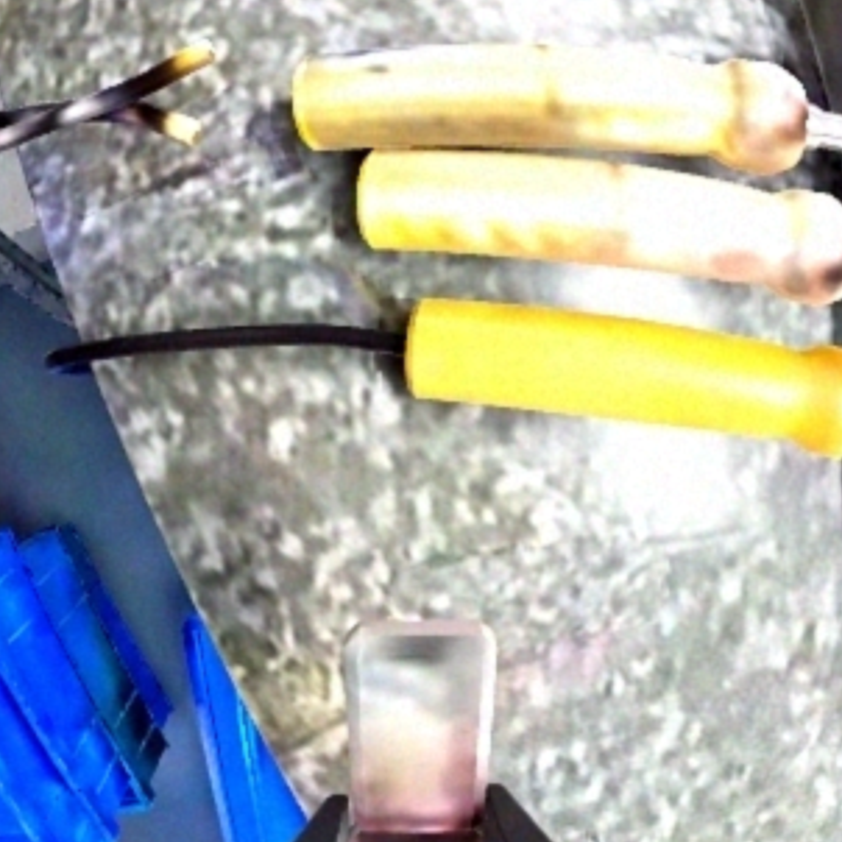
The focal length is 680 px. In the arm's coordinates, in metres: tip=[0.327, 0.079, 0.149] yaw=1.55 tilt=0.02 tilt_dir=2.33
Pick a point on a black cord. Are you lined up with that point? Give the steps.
Black cord: at (274, 333)
Spot straight below the gripper: (409, 561)
Error right in the image ≈ -0.037 m
Error up in the image ≈ 0.070 m
Image right, in the arm's axes = (cos(yaw), sin(yaw)) = (cos(1.55), sin(1.55)) = (0.021, 1.000)
Image up, in the arm's axes = (-sin(yaw), cos(yaw)) = (-1.000, 0.021)
Move = error right × image right + error up × image up = -0.037 × (0.021, 1.000) + 0.070 × (-1.000, 0.021) = (-0.071, -0.036) m
Target = tip + move = (0.327, 0.079) + (-0.071, -0.036) = (0.256, 0.043) m
Distance to move = √((-0.071)² + (-0.036)²) = 0.080 m
Lined up (within 0.02 m)? 0.080 ≥ 0.02, so no
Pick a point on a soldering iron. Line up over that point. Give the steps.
Soldering iron: at (795, 257)
Spot straight below the gripper: (409, 561)
Error right in the image ≈ 0.092 m
Error up in the image ≈ 0.096 m
Image right, in the arm's axes = (cos(yaw), sin(yaw)) = (cos(1.55), sin(1.55)) = (0.021, 1.000)
Image up, in the arm's axes = (-sin(yaw), cos(yaw)) = (-1.000, 0.021)
Move = error right × image right + error up × image up = 0.092 × (0.021, 1.000) + 0.096 × (-1.000, 0.021) = (-0.094, 0.094) m
Target = tip + move = (0.327, 0.079) + (-0.094, 0.094) = (0.233, 0.173) m
Distance to move = √((-0.094)² + 0.094²) = 0.133 m
Lined up before moving (within 0.02 m)? 0.133 ≥ 0.02, so no
